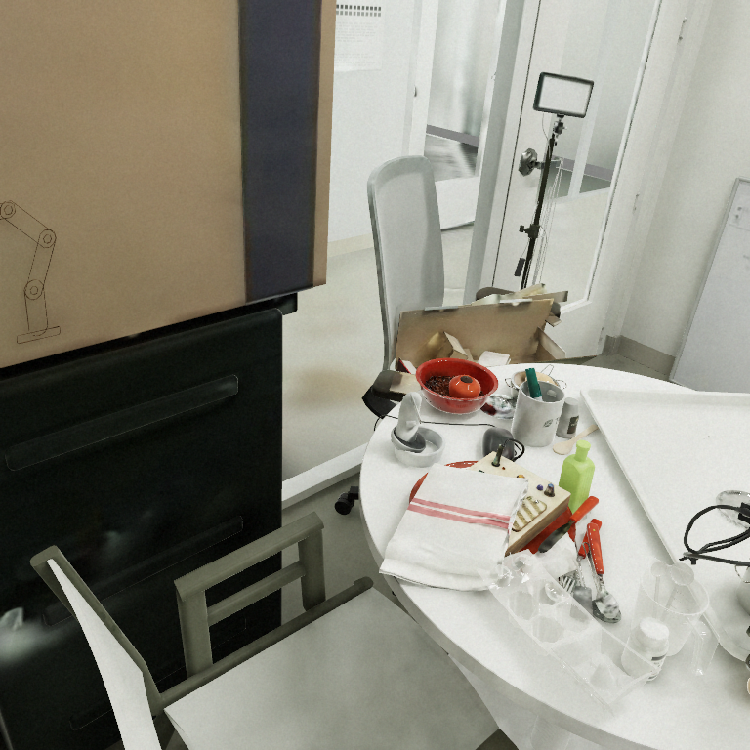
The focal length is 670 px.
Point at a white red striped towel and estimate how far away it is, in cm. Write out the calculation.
Pixel: (474, 523)
Opposite edges: (433, 587), (474, 470)
Size in the image = √((474 − 433)² + (587 − 470)²) = 124 px
Physical size ≈ 18.4 cm
Depth = focal length × physical size / size in the image = 670 × 18.4 / 124 = 99.4 cm
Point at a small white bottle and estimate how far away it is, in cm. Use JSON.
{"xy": [644, 650], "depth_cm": 78.5}
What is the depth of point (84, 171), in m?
0.908
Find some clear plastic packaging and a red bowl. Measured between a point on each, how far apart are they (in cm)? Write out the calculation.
Clear plastic packaging: at (525, 601), depth ≈ 87.6 cm
Red bowl: at (457, 365), depth ≈ 138.0 cm
Difference across the image ≈ 31.8 cm
Depth difference = 138.0 − 87.6 = 50.4 cm
Total distance = √(difference across the image² + depth difference²) = √(31.8² + 50.4²) = 59.6 cm
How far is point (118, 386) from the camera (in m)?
1.076
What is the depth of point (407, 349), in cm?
177.6
